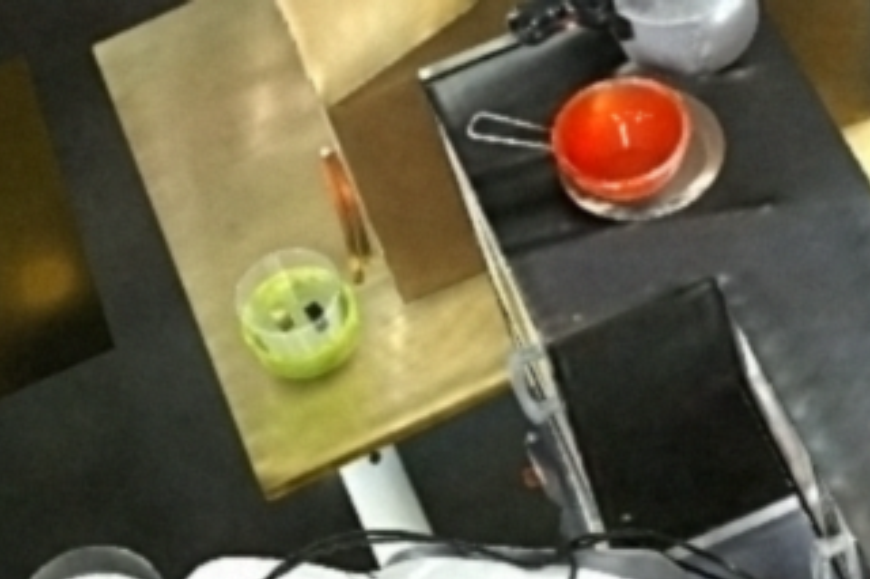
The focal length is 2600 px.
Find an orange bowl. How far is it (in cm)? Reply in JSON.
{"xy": [604, 120], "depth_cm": 213.5}
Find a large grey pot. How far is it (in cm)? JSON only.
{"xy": [675, 58], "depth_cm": 214.3}
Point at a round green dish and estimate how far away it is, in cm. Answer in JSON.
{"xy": [338, 349], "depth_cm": 273.0}
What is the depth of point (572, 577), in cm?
193.2
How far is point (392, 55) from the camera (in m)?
2.49
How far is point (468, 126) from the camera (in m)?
2.15
